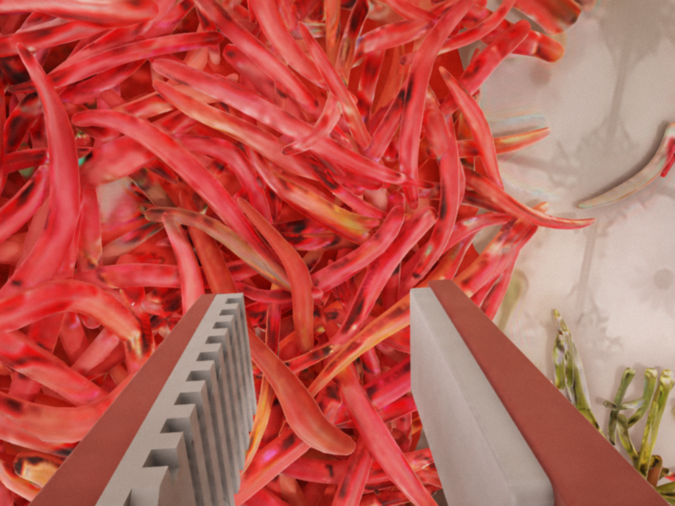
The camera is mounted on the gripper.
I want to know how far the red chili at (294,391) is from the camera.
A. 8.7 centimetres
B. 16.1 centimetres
B
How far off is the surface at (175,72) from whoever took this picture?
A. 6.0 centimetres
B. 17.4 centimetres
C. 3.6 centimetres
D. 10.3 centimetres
B
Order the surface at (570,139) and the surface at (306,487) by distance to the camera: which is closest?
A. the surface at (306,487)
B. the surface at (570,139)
A
